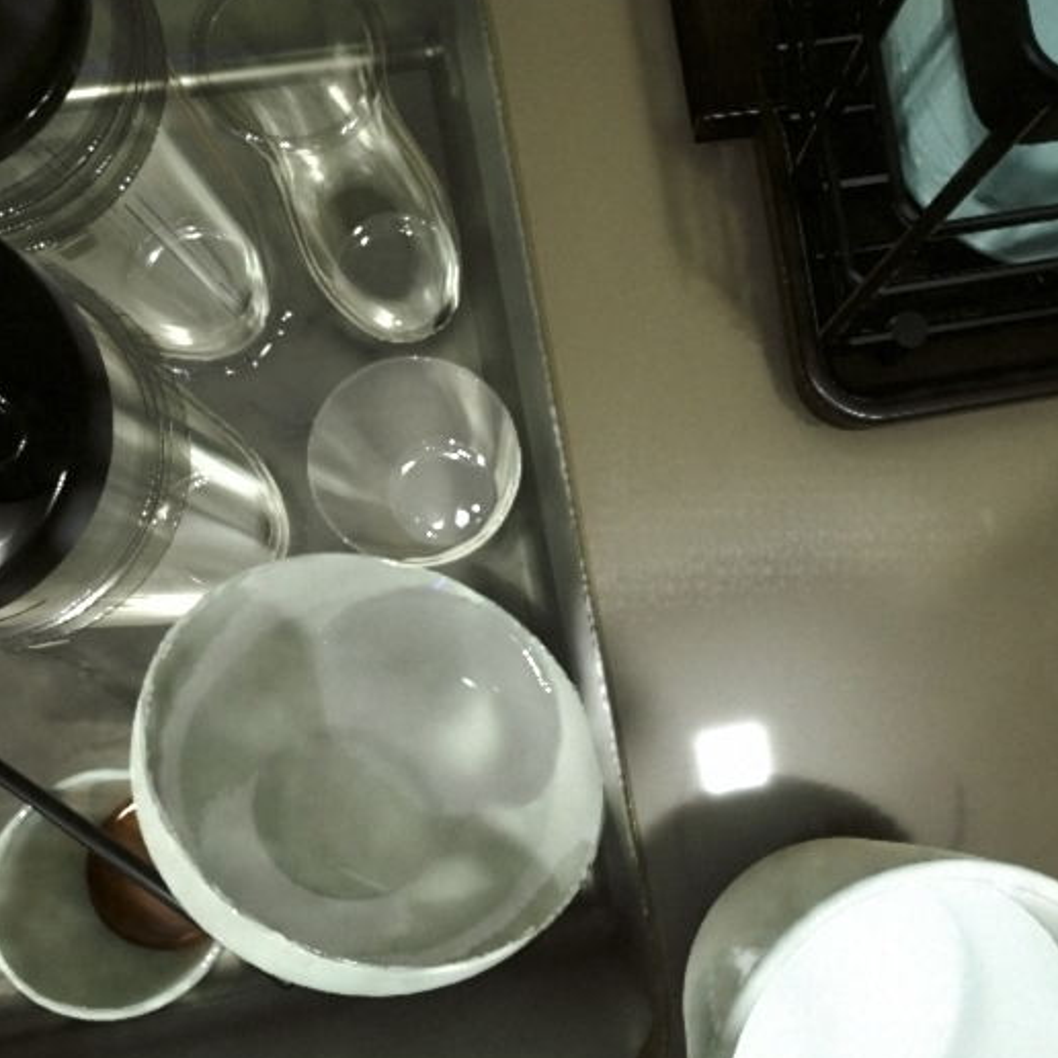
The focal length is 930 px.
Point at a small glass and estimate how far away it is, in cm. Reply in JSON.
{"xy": [415, 443], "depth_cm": 39.5}
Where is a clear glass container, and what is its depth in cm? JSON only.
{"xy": [380, 210], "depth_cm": 30.1}
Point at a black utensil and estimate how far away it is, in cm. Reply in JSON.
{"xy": [35, 794], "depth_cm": 32.4}
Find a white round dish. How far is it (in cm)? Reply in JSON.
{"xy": [318, 804], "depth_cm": 35.8}
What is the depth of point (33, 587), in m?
0.216
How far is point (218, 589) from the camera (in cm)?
31.9
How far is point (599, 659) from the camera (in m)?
0.234
